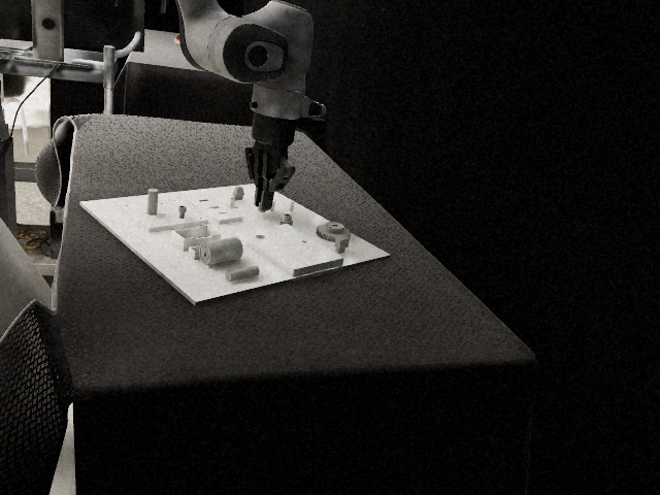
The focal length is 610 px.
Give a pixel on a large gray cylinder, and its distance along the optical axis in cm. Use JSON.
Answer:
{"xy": [227, 245], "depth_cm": 91.1}

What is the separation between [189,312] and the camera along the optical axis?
0.79m

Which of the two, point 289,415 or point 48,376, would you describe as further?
point 289,415

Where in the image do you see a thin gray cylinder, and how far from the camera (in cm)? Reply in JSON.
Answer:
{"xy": [242, 274], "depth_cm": 87.6}

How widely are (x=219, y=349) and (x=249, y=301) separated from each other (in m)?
0.13

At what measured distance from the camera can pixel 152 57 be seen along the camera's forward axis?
250.0cm

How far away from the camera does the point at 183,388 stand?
654mm

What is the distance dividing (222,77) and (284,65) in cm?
152.5

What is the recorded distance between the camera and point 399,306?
35.27 inches

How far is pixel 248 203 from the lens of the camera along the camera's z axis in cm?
117.5

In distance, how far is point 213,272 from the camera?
0.89 m

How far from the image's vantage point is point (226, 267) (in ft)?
2.99

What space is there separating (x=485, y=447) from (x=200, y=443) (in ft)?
1.29

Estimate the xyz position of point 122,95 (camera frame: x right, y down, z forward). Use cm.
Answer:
(-79.4, -58.1, 233.7)

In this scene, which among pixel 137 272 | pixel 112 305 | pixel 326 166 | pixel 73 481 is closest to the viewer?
pixel 112 305

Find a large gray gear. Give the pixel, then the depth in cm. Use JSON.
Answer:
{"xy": [328, 234], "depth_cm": 106.9}

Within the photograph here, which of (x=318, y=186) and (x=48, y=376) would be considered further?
(x=318, y=186)

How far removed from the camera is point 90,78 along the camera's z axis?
1.95 m

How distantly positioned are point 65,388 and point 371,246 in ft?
1.93

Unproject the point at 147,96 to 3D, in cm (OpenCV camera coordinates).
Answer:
(-69.8, -58.0, 234.6)
